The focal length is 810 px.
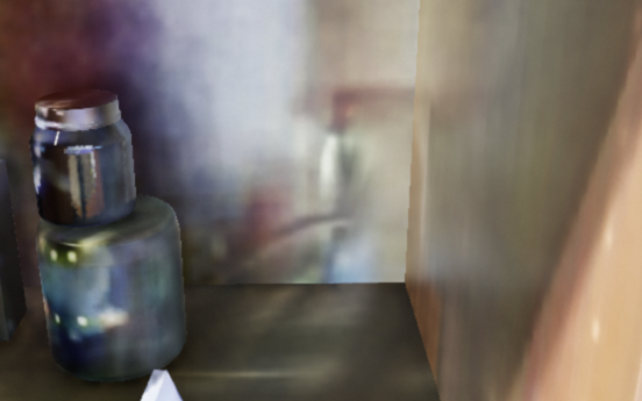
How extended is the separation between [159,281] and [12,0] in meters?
0.233

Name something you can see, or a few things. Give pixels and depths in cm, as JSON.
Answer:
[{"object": "jar", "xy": [77, 195], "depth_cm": 50.5}, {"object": "large cylindrical container", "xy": [100, 331], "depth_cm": 51.4}]

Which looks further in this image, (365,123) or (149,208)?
(365,123)

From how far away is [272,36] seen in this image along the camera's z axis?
590 millimetres

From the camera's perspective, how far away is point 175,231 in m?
0.534

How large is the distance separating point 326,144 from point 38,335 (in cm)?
25.6

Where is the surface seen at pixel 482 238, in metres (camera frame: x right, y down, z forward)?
(0.079, 0.019, 0.407)

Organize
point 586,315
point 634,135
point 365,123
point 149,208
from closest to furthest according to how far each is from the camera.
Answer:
point 634,135
point 586,315
point 149,208
point 365,123

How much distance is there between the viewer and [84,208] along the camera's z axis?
0.508 metres

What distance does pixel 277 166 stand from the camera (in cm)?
62.8

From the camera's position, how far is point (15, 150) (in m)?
0.612

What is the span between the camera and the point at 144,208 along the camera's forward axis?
54.8cm

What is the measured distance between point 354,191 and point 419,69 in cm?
10.9

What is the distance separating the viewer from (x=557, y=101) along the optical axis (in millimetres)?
293

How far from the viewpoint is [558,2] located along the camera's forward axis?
29.0 centimetres

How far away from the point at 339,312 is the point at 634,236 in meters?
0.407

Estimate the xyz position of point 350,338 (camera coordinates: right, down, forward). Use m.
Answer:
(0.021, 0.099, 0.588)

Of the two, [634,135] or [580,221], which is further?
[580,221]
